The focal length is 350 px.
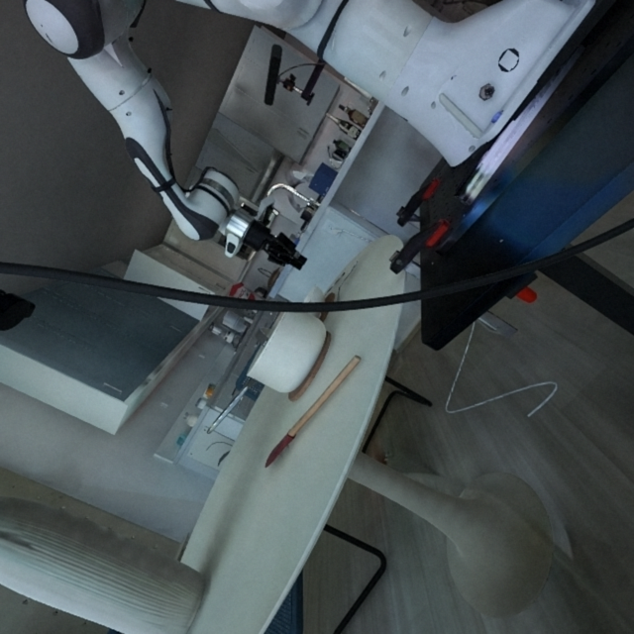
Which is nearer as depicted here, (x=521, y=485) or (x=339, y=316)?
(x=339, y=316)

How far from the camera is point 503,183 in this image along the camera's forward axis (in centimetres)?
41.8

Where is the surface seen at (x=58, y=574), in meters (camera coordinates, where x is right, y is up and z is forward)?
(-0.402, -0.400, 0.539)

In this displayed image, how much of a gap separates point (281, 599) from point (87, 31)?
2.557ft

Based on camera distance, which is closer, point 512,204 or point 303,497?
point 512,204

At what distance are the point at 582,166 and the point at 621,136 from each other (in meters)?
0.031

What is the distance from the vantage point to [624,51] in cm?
33.0

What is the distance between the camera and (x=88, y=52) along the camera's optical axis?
524 millimetres

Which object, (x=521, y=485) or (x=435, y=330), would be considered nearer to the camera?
(x=435, y=330)

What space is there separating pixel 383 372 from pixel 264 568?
0.296m

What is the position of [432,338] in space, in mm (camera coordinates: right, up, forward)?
(130, -24, 391)

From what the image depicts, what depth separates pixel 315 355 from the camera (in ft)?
2.466

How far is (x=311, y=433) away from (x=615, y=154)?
49.5cm

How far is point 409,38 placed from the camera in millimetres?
426

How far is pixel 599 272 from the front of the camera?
550mm

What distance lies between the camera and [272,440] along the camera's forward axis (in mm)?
790

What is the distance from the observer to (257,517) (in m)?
0.589
